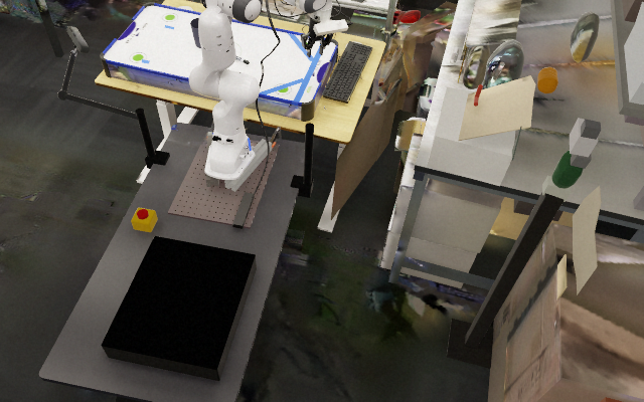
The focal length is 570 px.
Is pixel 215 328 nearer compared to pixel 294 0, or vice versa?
pixel 215 328

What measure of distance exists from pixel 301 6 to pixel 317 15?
0.12 meters

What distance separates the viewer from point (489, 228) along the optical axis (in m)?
2.44

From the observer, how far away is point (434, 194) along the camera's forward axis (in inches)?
93.55

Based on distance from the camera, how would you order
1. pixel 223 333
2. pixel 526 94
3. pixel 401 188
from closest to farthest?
pixel 223 333 < pixel 526 94 < pixel 401 188

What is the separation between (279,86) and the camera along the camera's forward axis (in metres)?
2.53

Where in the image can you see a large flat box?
(179,333)

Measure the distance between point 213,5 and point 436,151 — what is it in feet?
3.07

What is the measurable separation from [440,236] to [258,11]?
132.7 centimetres

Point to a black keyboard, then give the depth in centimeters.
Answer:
[344, 79], 266.7 centimeters

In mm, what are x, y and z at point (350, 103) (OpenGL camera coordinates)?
(133, 453, -2613)

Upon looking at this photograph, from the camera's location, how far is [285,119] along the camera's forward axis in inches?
99.44

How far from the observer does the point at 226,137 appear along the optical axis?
6.972ft

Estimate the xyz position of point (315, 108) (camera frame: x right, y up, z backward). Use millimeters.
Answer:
(-30, 421, -2556)

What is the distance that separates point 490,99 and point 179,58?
55.82 inches

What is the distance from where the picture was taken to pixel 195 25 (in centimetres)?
264.7

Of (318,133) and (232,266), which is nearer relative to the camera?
(232,266)

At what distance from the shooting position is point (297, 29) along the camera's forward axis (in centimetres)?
295.5

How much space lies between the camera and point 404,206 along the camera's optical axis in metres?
2.48
